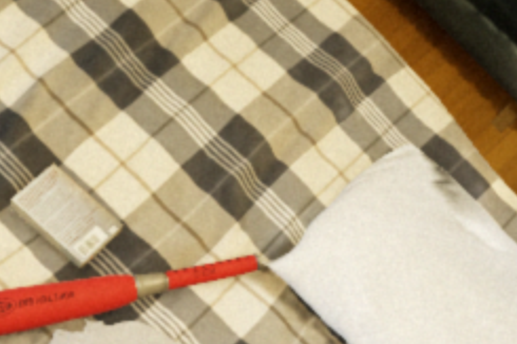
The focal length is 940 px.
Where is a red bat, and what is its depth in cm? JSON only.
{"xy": [28, 309], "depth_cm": 155.0}
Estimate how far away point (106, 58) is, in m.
1.805
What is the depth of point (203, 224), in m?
1.732
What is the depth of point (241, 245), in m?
1.734
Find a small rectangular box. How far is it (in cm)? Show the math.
Pixel: (68, 207)
Edge pixels: (29, 183), (101, 247)
Apparent span = √((101 - 29)² + (247 - 183)²) = 96 px
Real span ≈ 17.2 cm
Distance from the camera = focal length · real span / apparent span = 940 · 17.2 / 96 = 168.4 cm
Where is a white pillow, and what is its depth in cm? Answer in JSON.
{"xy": [427, 328], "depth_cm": 163.6}
